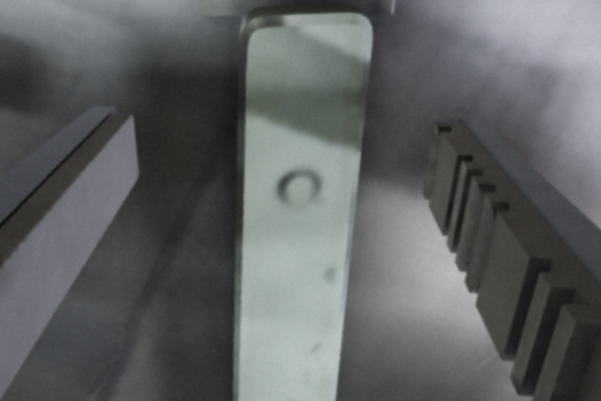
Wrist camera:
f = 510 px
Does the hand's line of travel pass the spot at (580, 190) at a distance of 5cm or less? no
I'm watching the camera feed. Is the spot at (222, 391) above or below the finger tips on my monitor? below
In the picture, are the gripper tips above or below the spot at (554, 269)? above
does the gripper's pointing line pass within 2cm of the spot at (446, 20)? no
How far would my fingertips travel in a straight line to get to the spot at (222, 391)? 8.3cm
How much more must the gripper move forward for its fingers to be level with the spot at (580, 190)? 3.6cm
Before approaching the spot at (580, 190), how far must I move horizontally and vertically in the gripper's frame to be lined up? right 6.9cm / down 2.4cm
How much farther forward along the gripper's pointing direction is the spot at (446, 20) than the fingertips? 2.3cm
